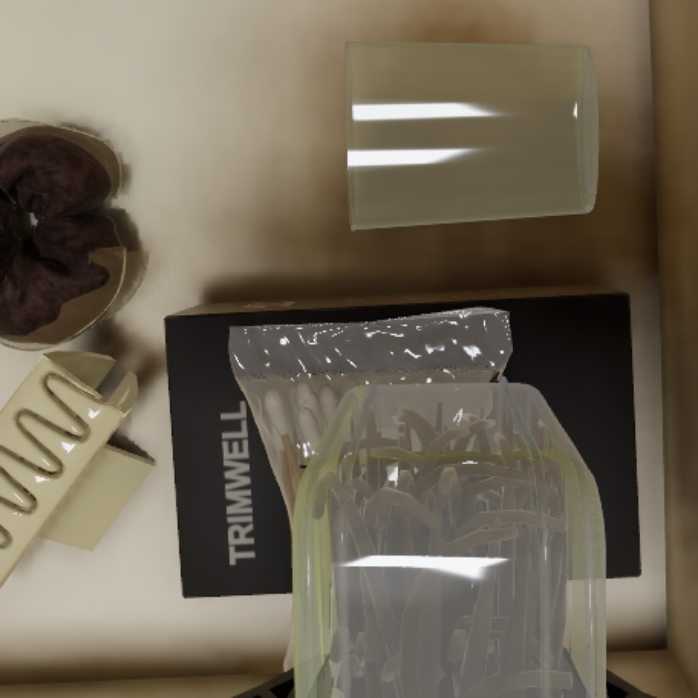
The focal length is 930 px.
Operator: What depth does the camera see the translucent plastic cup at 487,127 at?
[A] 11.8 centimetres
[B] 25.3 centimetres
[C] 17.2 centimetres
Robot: [B] 25.3 centimetres
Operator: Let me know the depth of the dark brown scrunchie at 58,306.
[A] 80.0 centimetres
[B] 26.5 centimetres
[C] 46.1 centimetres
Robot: [B] 26.5 centimetres
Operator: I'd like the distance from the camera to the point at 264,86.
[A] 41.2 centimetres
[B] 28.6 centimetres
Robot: [B] 28.6 centimetres
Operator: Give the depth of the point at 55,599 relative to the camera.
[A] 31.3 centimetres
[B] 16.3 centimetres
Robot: [A] 31.3 centimetres
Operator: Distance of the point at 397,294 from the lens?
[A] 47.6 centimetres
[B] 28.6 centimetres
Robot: [B] 28.6 centimetres
